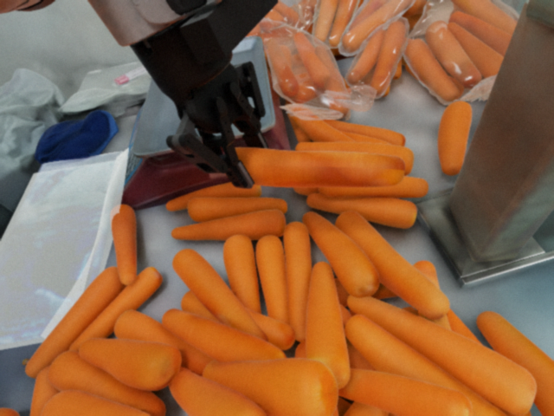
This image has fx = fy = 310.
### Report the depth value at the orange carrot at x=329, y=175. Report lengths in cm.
31.3

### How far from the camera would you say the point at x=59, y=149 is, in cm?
69.8

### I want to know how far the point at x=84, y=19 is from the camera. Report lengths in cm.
86.8

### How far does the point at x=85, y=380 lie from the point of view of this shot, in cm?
35.8

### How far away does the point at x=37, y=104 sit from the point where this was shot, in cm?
77.3

